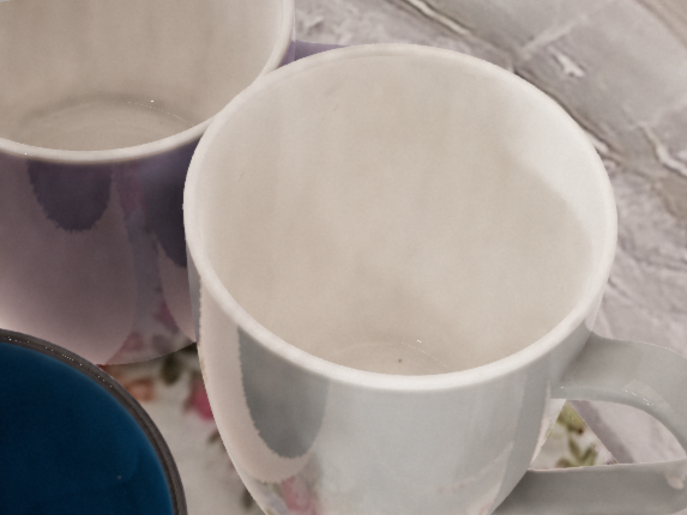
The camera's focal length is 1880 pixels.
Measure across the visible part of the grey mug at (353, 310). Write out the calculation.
Physical span ≈ 8.0 cm
Opposite edges: (196, 341), (613, 260)
Apparent span = √((613 - 196)² + (341 - 260)²) = 425 px
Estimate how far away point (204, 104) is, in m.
0.47
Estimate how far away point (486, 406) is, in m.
0.34
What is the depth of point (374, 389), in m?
0.33
